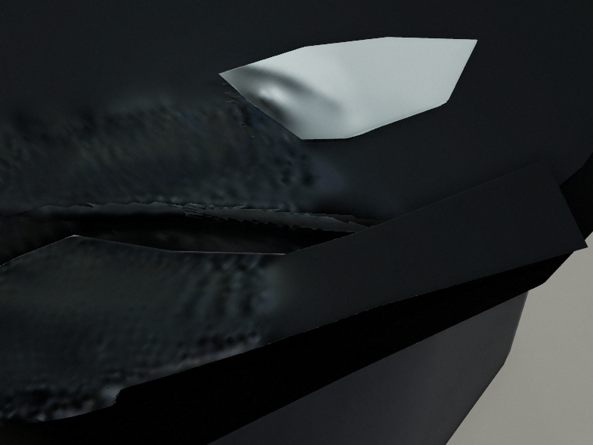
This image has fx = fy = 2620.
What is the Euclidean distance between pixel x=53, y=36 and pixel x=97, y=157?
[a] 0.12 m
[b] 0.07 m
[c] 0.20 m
b
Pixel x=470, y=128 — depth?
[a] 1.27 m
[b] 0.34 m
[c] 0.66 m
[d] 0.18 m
a
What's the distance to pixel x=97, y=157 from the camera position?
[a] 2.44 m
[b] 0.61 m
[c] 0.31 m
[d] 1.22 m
d
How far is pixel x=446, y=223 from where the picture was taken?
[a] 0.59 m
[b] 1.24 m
b
